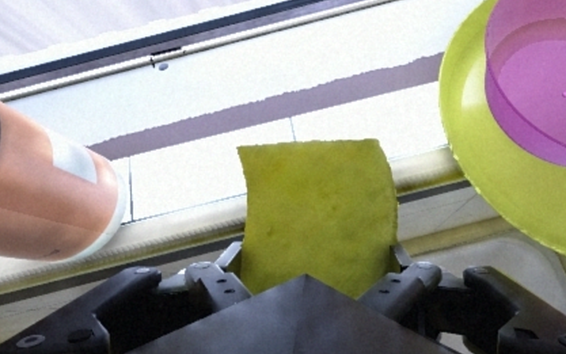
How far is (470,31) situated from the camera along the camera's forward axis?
23.5 centimetres

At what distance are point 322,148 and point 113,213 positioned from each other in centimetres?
13.2

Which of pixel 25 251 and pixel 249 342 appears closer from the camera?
pixel 249 342

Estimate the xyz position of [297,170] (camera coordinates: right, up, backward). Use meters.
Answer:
(0.009, 0.004, -0.190)

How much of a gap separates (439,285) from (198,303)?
0.079 m

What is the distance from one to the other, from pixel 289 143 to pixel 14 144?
0.114 metres

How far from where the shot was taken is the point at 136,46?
1.064ft

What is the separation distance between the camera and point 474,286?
0.128m

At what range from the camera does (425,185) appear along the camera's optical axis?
0.759ft

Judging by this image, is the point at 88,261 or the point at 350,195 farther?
the point at 88,261

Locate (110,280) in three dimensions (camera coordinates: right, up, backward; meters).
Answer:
(-0.054, -0.033, -0.142)

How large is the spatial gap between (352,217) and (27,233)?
0.149 meters

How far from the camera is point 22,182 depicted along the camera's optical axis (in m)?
0.186

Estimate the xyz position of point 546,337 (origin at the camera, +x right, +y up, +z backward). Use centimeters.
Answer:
(6.2, -3.7, -9.0)

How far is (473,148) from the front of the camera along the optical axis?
0.225 metres

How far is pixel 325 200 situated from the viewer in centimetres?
18.6

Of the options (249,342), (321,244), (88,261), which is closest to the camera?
(249,342)

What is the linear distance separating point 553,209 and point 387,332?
0.196 metres

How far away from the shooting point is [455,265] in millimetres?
528

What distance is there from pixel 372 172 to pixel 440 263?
1.265ft

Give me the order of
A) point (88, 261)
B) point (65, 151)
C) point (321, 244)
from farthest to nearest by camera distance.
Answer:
point (88, 261)
point (65, 151)
point (321, 244)

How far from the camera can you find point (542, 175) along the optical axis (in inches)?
8.35
